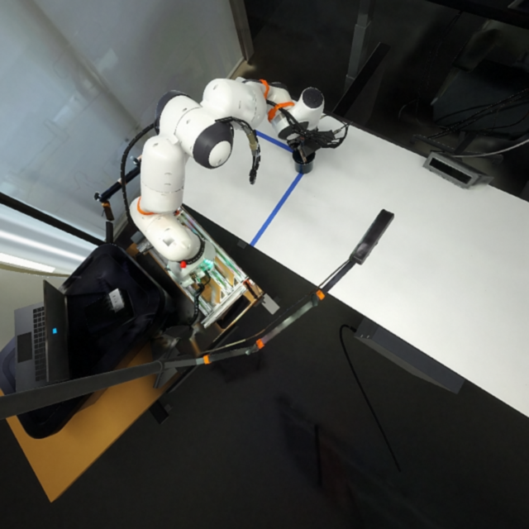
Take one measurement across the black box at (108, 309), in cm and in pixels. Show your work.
Real span ≈ 12.4 cm
Edge pixels: (101, 297), (118, 327)
Apparent span = √((118 - 101)² + (327 - 297)²) = 34 px
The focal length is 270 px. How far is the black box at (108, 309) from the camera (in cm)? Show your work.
Depth = focal length × real span / apparent span = 270 × 12.4 / 34 = 98.5 cm
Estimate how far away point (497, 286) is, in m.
1.082
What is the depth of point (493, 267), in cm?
109.9
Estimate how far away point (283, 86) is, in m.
0.904
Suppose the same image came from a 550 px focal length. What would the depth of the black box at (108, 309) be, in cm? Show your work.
Depth = focal length × real span / apparent span = 550 × 12.4 / 34 = 200.6 cm
